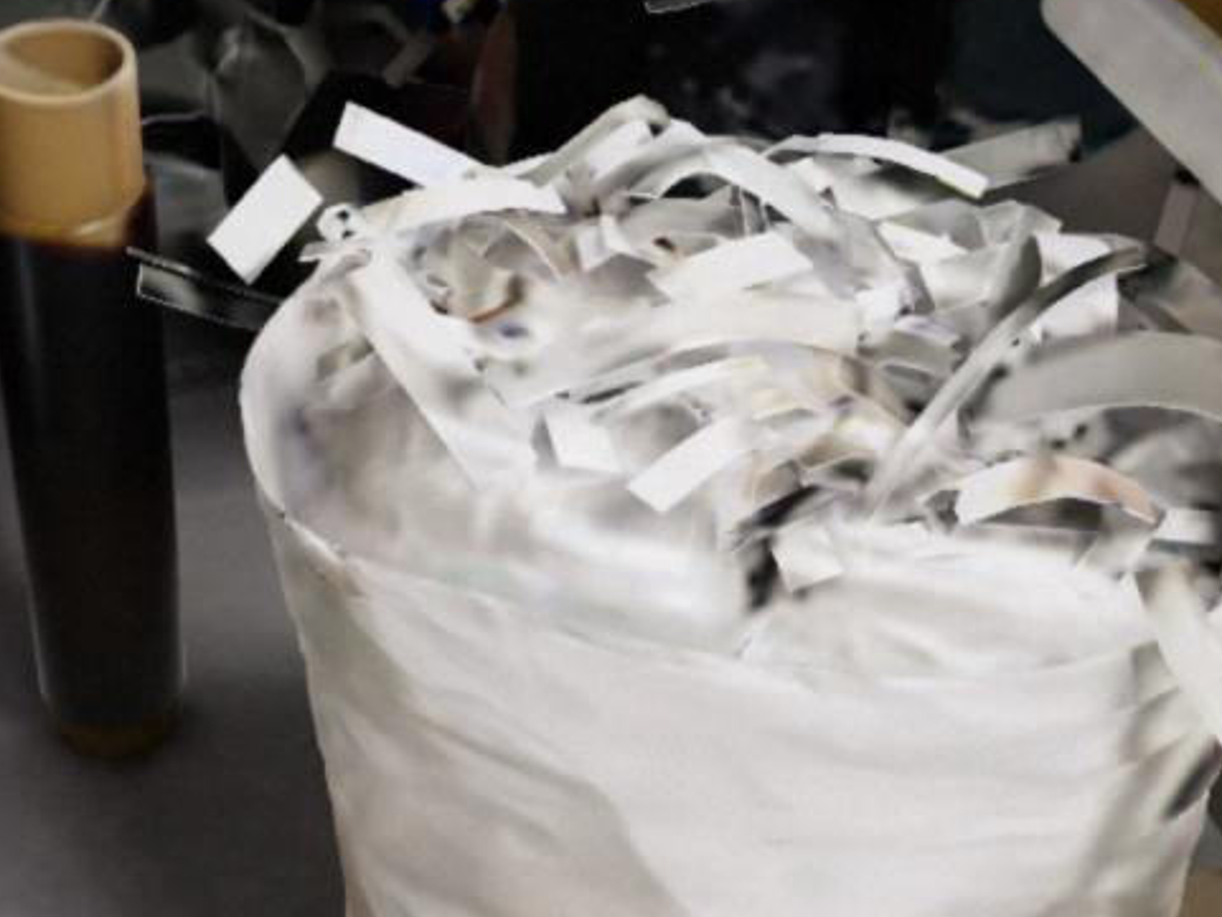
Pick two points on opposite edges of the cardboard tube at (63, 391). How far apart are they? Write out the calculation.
Physical span ≈ 10.1 cm
Edge pixels: (2, 396), (167, 383)
Span in the image = √((167 - 2)² + (396 - 383)²) = 166 px
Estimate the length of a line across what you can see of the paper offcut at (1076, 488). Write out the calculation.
Physical span ≈ 6.7 cm
Edge pixels: (960, 490), (1142, 488)
Span in the image = √((1142 - 960)² + (490 - 488)²) = 182 px
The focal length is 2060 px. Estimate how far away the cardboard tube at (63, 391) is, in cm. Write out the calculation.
Distance from the camera = focal length × physical span / span in the image = 2060 × 10.1 / 166 = 125.3 cm
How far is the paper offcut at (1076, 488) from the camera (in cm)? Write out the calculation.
Distance from the camera = focal length × physical span / span in the image = 2060 × 6.7 / 182 = 75.8 cm
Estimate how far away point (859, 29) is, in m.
1.346
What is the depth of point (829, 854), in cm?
76.2
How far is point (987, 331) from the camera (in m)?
0.831
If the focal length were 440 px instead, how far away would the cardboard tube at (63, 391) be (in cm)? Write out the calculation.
Distance from the camera = focal length × physical span / span in the image = 440 × 10.1 / 166 = 26.8 cm
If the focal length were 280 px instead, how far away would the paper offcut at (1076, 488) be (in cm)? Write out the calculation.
Distance from the camera = focal length × physical span / span in the image = 280 × 6.7 / 182 = 10.3 cm
